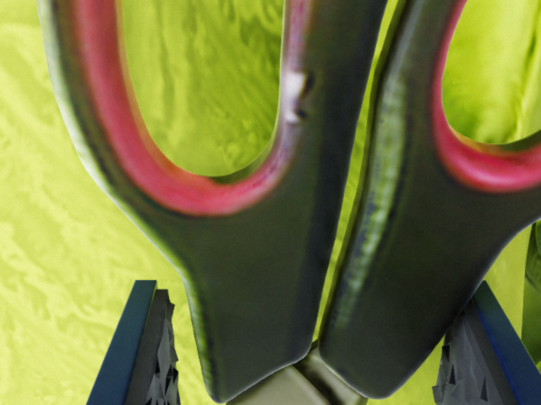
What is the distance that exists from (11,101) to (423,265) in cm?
8.2

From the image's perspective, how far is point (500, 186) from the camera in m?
0.084

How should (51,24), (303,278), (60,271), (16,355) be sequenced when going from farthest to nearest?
1. (16,355)
2. (60,271)
3. (303,278)
4. (51,24)

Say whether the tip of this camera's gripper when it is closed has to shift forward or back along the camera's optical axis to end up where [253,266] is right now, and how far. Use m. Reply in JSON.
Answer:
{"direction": "back", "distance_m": 0.018}

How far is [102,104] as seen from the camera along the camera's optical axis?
3.07 inches

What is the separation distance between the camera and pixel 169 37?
0.112 meters

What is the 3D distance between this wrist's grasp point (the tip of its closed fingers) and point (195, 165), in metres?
0.040

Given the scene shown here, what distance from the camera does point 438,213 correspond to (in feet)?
0.283

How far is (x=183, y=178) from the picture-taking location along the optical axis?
89mm

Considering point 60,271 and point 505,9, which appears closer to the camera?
point 505,9

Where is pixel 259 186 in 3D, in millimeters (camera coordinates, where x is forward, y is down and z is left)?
(85, -2, 1)

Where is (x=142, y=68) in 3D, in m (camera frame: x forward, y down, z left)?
(0.113, -0.024, 0.023)

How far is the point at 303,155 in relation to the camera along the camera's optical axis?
0.268ft

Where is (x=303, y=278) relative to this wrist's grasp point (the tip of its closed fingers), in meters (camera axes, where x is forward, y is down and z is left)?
(-0.017, -0.014, 0.002)

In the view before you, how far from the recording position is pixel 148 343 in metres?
0.092

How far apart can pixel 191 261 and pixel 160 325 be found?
12 millimetres

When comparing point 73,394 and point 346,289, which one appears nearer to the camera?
point 346,289

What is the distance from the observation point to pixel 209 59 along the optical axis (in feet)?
0.384

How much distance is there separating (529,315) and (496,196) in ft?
0.395

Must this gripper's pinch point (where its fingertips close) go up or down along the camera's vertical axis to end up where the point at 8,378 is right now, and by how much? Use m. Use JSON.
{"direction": "down", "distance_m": 0.024}

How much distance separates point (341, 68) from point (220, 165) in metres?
0.050

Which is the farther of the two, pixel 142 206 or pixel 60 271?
pixel 60 271

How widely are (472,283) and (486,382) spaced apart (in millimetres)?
14

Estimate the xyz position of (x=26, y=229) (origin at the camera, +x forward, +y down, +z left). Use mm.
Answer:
(134, 6, 52)

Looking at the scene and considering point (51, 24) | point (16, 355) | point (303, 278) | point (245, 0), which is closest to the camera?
point (51, 24)

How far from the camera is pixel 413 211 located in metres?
0.086
